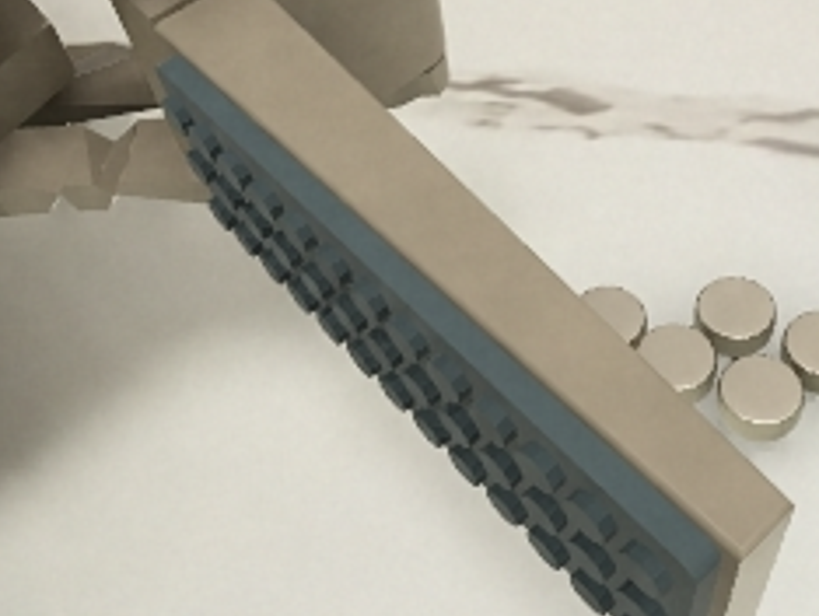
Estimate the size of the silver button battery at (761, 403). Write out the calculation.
Actual span ≈ 1.2 cm
Edge pixels: (761, 353), (761, 441)
Apparent span = 441 − 353 = 88 px
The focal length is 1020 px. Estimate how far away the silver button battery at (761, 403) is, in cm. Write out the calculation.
Distance = focal length × actual span ÷ apparent span = 1020 × 1.2 ÷ 88 = 13.9 cm
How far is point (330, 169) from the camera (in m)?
0.069
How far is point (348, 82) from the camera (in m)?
0.074
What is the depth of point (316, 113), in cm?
7.2
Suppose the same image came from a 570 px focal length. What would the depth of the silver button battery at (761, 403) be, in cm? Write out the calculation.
Distance = focal length × actual span ÷ apparent span = 570 × 1.2 ÷ 88 = 7.8 cm
